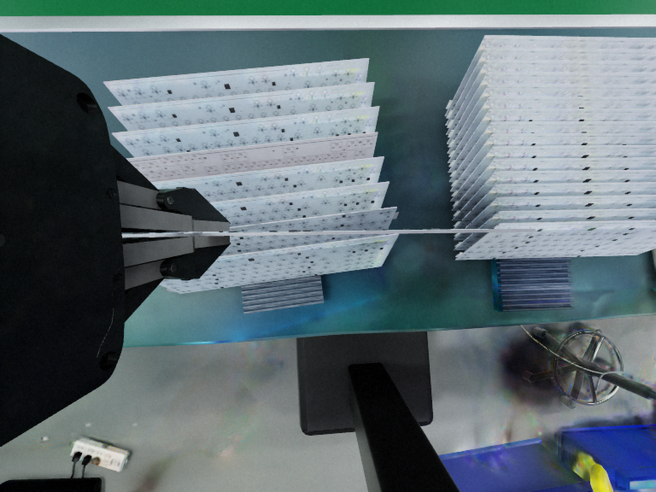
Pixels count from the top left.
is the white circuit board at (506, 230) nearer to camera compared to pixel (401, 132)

Yes

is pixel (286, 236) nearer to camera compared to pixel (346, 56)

Yes

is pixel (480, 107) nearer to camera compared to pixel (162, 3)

Yes

